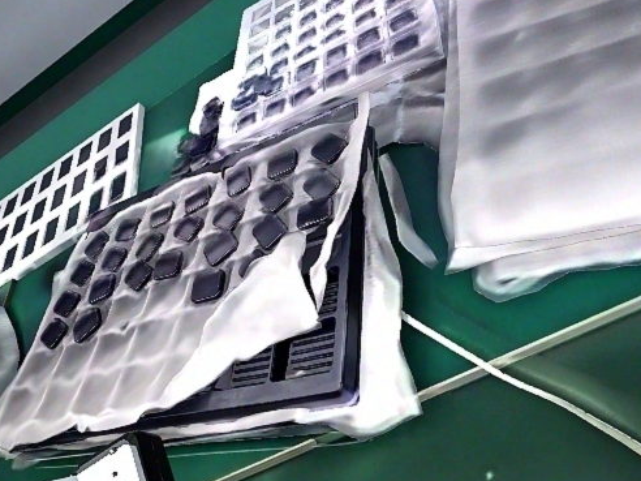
In camera coordinates, pixel (332, 35) has a depth of 0.88 m.
Relative to the camera, the dark rounded-square block @ (335, 149) sits at a depth of 0.68 m.
The range from the camera to pixel (21, 309) is 1.02 m.
From the camera's viewpoint, the closer of pixel (265, 325) and pixel (201, 224) is pixel (265, 325).
From the viewpoint of this photo, pixel (487, 335) is 0.51 m away.
